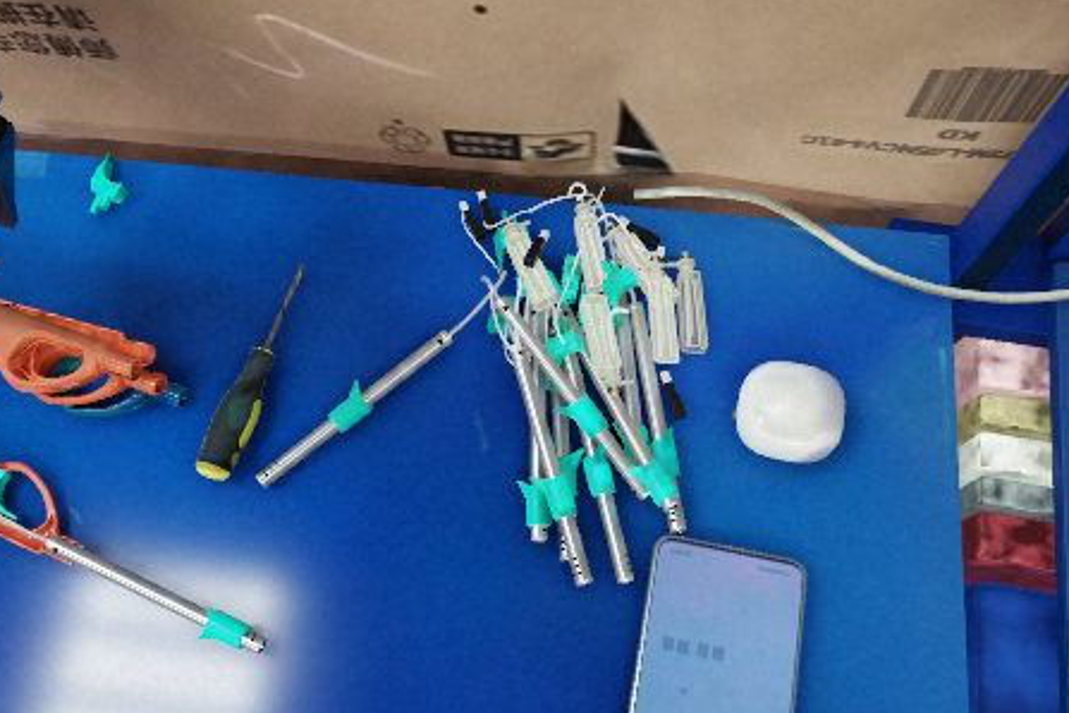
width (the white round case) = 5.4cm
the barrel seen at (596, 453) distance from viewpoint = 47.3cm
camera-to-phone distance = 43.2cm
